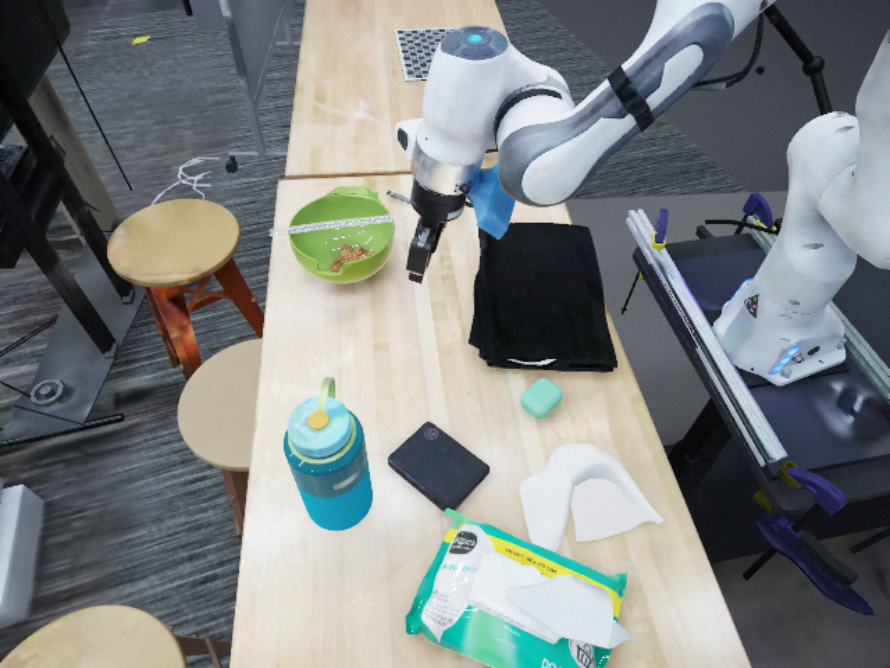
I'd like to know the width of the black portable drive. Give it in millimeters.
120 millimeters
What's the depth of the black portable drive in this frame? Give it in millimeters.
802 millimeters
Of the blue water bottle at (344, 476) and the black folded cloth, which lies nearer to the camera?
the blue water bottle
